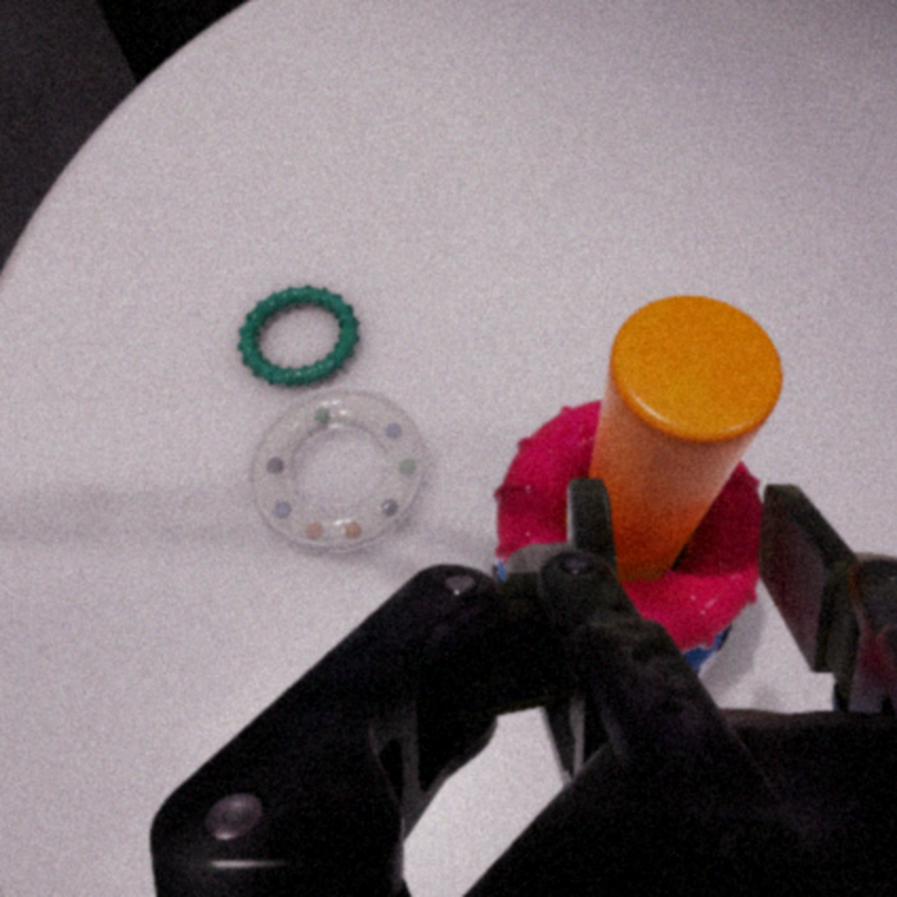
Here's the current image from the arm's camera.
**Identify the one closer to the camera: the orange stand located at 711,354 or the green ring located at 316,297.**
orange stand

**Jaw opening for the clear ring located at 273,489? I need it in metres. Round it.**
0.08

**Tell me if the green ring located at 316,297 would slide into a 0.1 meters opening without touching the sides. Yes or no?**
Yes.

